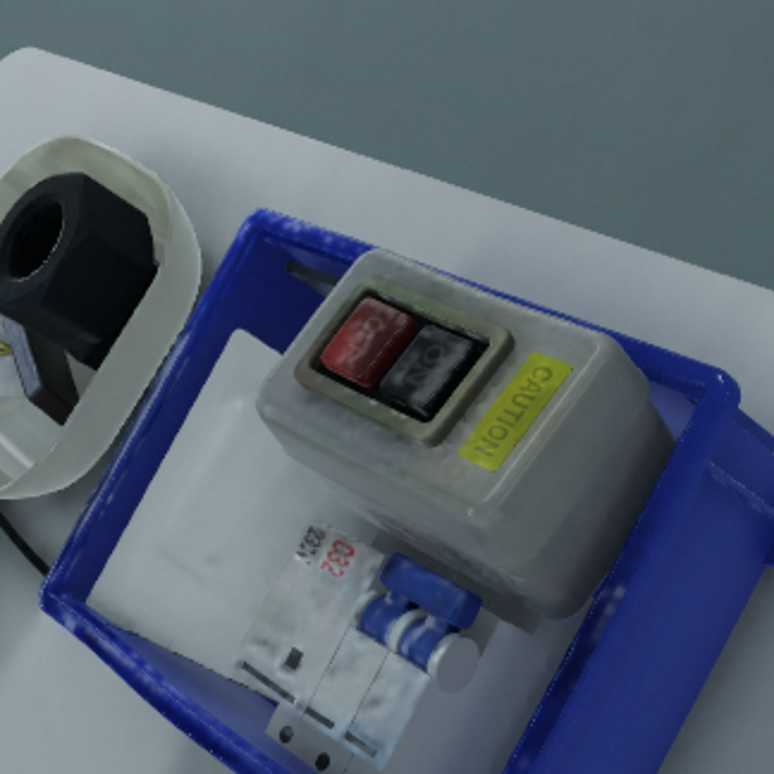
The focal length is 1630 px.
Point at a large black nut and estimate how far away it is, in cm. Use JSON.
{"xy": [91, 261], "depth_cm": 58.5}
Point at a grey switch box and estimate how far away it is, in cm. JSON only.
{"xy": [452, 457], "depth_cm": 37.9}
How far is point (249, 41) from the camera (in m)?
2.010
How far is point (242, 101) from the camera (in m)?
1.969
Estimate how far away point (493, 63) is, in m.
1.701
